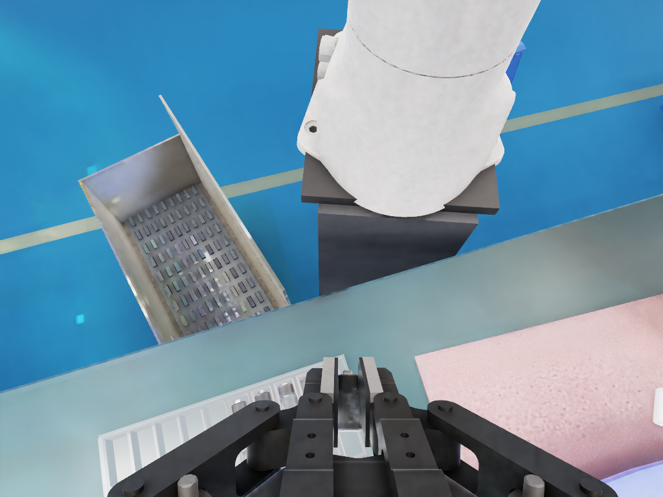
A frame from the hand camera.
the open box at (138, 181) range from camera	0.781 metres
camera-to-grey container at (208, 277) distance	0.794 metres
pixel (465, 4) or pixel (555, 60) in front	pixel (465, 4)
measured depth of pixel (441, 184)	0.346 metres
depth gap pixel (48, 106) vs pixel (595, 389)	1.039 metres
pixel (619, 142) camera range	1.349 metres
